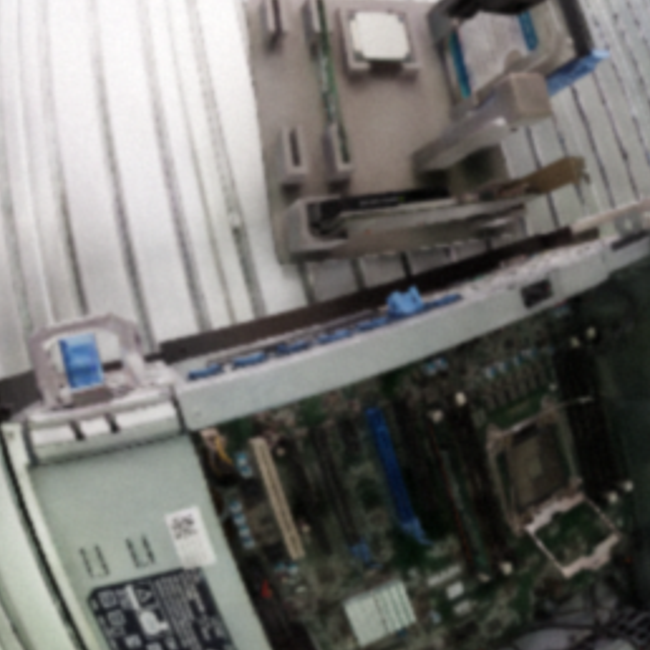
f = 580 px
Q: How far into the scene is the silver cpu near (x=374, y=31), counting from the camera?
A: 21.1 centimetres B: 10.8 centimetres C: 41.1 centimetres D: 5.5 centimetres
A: C
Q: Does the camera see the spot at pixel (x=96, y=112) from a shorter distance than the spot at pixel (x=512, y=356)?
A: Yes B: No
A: A
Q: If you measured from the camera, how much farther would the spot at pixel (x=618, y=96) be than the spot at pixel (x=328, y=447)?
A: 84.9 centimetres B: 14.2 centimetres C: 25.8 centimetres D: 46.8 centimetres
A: B
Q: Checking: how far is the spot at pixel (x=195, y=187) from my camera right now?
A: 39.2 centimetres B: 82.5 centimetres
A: A
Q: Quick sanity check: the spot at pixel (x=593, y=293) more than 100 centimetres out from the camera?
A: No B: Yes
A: A
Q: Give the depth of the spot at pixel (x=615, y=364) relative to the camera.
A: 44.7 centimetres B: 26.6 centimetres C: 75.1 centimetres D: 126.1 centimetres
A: A
